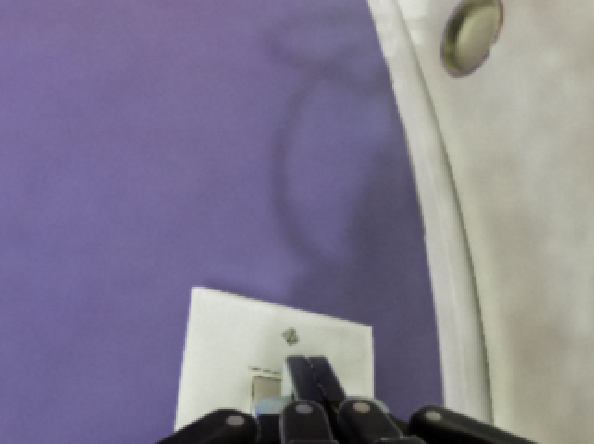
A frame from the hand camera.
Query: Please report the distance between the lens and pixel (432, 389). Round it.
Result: Approximately 0.21 m.
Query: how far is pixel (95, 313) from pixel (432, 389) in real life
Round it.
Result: Around 0.15 m, point to point.
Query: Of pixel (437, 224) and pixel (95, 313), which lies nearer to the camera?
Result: Pixel (95, 313), by the look of it.
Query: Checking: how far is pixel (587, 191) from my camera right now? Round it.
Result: The depth is 0.18 m.
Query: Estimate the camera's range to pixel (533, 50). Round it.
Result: Its depth is about 0.23 m.
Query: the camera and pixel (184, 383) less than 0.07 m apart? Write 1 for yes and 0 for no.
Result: 0
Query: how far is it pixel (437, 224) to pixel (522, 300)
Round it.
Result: approx 0.07 m
